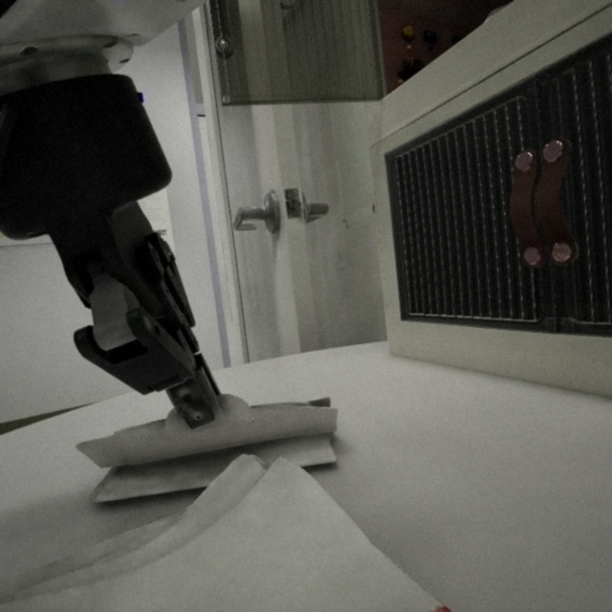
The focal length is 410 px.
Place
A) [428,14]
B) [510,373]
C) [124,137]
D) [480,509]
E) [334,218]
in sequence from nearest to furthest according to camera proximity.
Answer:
[124,137] → [480,509] → [510,373] → [428,14] → [334,218]

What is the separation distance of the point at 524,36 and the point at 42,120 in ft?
1.145

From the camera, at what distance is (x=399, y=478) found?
224 millimetres

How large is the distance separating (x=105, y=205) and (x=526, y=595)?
0.671ft

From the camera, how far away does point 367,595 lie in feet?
0.324

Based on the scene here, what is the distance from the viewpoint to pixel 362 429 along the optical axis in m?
0.299

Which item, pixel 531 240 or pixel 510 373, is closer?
pixel 531 240

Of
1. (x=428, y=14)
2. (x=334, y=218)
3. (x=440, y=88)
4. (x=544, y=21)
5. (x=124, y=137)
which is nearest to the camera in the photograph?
(x=124, y=137)

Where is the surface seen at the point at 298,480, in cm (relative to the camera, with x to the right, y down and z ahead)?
(-0.2, 5.3, 12.3)

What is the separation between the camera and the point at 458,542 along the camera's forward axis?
16.8 cm

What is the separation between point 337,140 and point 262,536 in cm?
114.8

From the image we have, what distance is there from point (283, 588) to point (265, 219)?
806 mm

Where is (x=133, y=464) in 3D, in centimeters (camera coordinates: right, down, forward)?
(-11.2, 10.3, 26.5)

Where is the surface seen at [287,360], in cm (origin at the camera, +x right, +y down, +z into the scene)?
(-2.7, 7.9, 58.4)

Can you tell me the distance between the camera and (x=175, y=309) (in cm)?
19.7

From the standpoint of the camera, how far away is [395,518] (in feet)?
0.620

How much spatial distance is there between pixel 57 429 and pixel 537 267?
1.496 feet

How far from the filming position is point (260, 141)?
90.8 centimetres

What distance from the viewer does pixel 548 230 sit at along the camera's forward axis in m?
0.315

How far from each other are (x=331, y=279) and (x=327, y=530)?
116.3 centimetres

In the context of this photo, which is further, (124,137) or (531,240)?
(531,240)

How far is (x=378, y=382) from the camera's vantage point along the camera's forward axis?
419 millimetres

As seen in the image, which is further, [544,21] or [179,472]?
[544,21]
